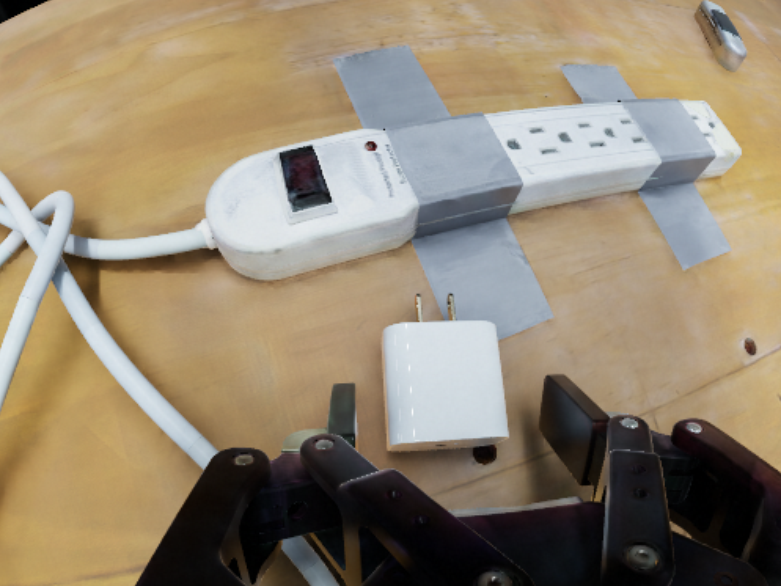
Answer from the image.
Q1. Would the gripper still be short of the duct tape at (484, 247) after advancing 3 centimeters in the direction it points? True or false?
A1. true

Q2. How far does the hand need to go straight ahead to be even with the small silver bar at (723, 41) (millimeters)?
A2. approx. 169 millimeters

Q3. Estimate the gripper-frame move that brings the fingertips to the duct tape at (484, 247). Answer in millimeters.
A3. right by 27 millimeters, then up by 44 millimeters, then forward by 60 millimeters

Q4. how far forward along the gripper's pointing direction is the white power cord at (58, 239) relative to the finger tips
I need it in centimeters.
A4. approx. 1.9 centimeters

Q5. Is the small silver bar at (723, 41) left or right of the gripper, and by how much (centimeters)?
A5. right by 26.6 centimeters

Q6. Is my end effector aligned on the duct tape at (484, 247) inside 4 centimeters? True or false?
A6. false

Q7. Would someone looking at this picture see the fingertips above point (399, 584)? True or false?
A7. true

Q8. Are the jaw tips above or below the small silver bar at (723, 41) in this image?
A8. below

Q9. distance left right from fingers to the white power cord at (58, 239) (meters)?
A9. left by 0.145 meters

